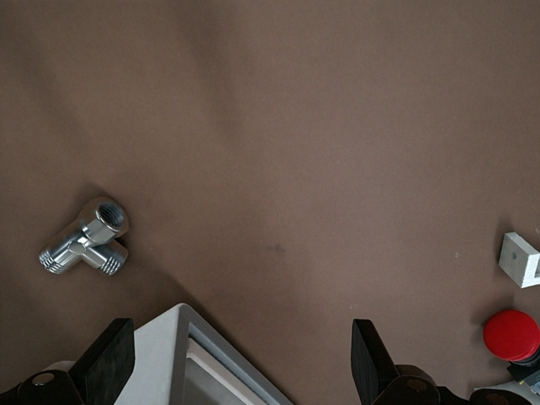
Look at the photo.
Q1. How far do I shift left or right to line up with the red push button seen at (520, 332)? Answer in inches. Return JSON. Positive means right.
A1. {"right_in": 7.7}

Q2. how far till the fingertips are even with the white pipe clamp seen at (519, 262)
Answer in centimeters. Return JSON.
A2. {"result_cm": 11.1}

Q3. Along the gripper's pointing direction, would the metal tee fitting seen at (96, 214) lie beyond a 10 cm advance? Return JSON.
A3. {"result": false}

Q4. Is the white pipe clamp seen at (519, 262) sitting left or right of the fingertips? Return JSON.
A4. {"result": "right"}

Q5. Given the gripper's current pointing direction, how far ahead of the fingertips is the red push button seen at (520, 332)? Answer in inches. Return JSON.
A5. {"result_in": 5.0}

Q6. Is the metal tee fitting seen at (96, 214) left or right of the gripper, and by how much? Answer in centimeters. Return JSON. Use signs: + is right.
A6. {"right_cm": -8.8}

